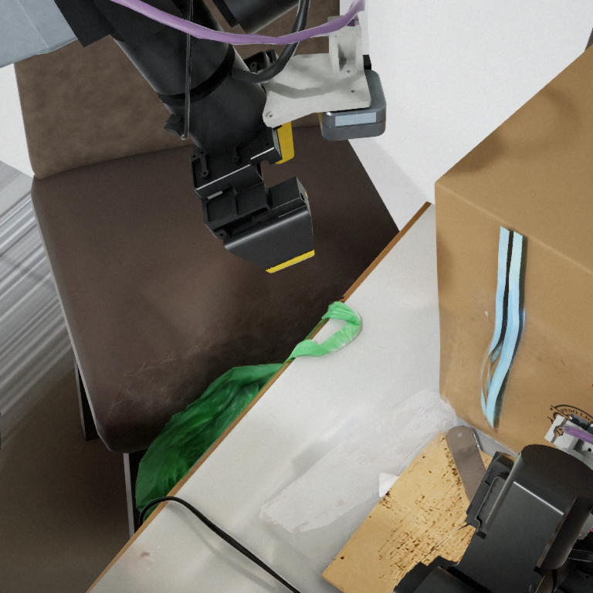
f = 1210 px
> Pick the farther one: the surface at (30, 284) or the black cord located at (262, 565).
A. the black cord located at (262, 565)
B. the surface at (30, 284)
B
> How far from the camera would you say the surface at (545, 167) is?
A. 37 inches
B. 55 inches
A
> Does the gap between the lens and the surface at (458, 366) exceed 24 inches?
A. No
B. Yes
B
